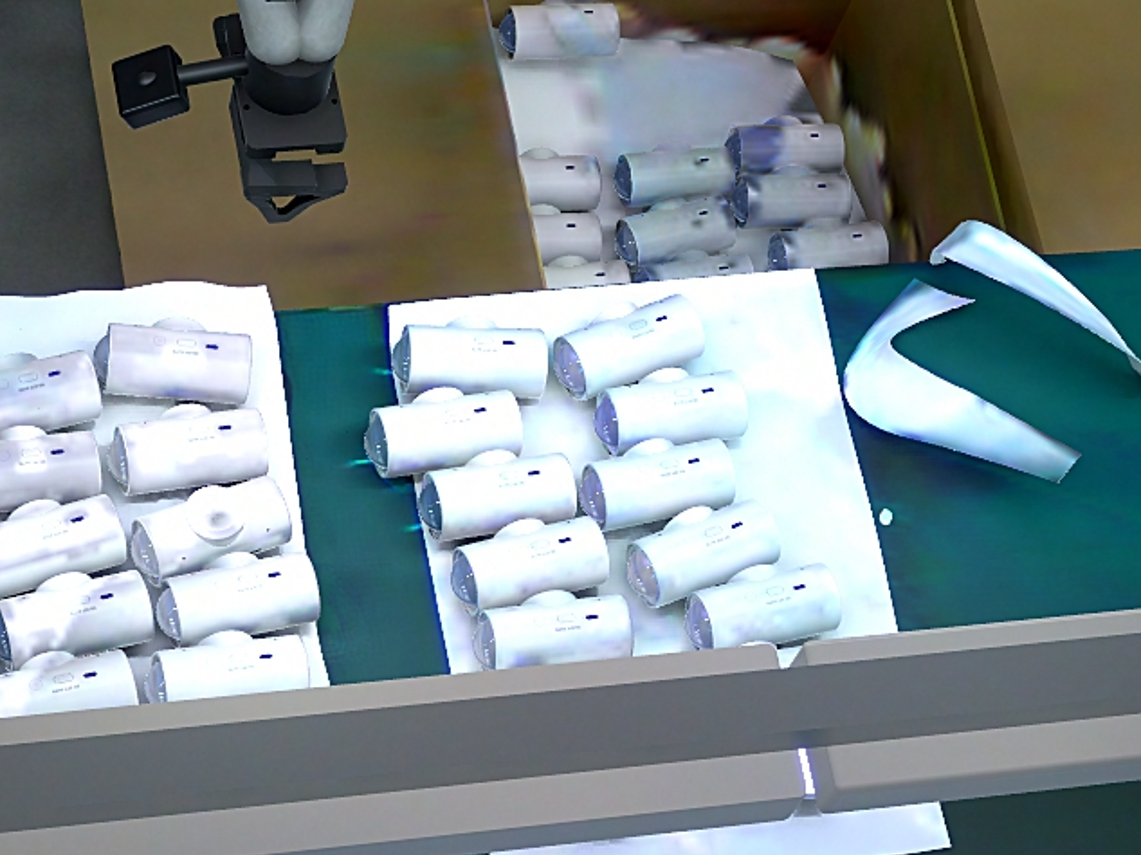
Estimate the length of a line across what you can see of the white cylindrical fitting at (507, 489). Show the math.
True span ≈ 10.7 cm
Edges: (418, 504), (574, 478)
Span in pixels = √((574 − 418)² + (504 − 478)²) = 158 px
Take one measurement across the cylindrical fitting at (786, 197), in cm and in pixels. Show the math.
True span ≈ 10.8 cm
Edges: (730, 197), (852, 197)
Span in pixels = 852 − 730 = 122 px
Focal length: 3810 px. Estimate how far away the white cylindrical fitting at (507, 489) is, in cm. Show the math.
Distance = focal length × true span ÷ span in pixels = 3810 × 10.7 ÷ 158 = 258.0 cm
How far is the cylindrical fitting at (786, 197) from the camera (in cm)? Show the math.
Distance = focal length × true span ÷ span in pixels = 3810 × 10.8 ÷ 122 = 337.3 cm
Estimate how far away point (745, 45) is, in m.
3.546
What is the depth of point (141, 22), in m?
3.101
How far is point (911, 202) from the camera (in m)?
3.397
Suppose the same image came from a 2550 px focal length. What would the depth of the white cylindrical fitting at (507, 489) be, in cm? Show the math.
Distance = focal length × true span ÷ span in pixels = 2550 × 10.7 ÷ 158 = 172.7 cm
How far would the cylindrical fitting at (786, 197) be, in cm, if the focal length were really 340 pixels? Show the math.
Distance = focal length × true span ÷ span in pixels = 340 × 10.8 ÷ 122 = 30.1 cm
